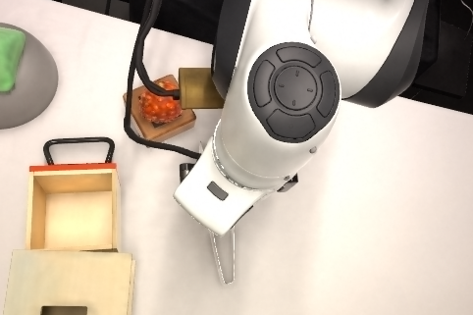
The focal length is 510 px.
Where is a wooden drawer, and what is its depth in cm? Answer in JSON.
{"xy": [90, 206], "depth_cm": 77.2}
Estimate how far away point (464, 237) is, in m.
0.90
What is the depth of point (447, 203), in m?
0.91
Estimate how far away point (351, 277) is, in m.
0.83
